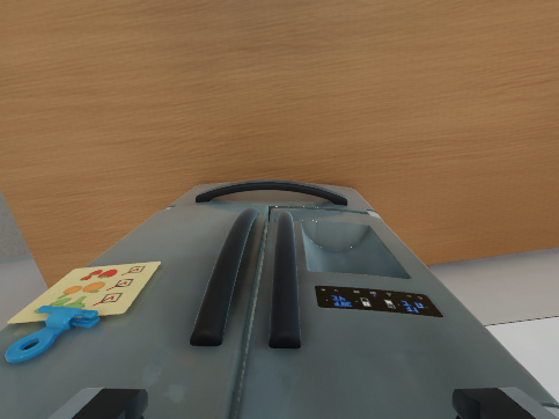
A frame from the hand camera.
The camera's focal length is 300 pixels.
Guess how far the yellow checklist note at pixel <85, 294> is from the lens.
24.1 centimetres.
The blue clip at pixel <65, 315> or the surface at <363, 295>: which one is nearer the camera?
The blue clip at pixel <65, 315>.
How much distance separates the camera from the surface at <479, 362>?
18.4 centimetres.
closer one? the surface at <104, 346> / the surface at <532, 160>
The surface at <104, 346>.
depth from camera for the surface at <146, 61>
61.7 centimetres.
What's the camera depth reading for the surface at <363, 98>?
62.6 centimetres.
